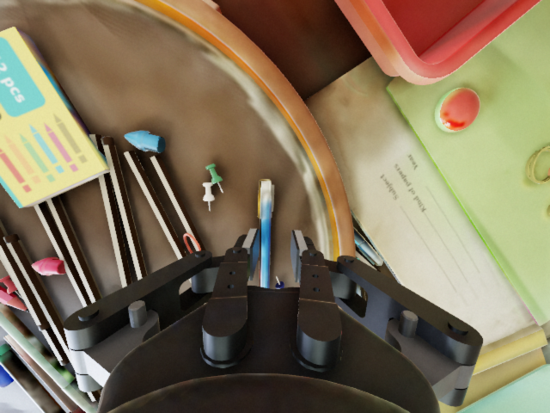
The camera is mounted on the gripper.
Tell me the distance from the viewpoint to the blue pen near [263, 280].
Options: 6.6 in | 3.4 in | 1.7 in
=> 6.6 in
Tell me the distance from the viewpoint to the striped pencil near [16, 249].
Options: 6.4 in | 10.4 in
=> 6.4 in
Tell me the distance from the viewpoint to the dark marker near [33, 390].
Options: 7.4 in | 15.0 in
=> 7.4 in
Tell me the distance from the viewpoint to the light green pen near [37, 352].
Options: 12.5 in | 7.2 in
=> 7.2 in
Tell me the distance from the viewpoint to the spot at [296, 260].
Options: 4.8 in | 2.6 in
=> 4.8 in
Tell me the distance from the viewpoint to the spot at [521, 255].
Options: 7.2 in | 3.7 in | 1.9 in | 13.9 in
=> 7.2 in
